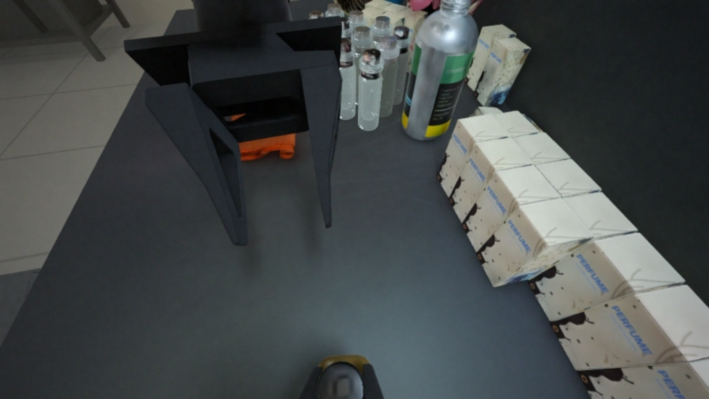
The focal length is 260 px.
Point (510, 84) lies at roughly 40.6 cm from the camera.
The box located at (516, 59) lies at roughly 37.2 cm from the camera.
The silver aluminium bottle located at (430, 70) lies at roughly 29.9 cm from the camera.
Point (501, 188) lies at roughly 21.9 cm from the camera.
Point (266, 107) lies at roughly 16.6 cm from the camera.
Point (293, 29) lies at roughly 12.8 cm from the camera.
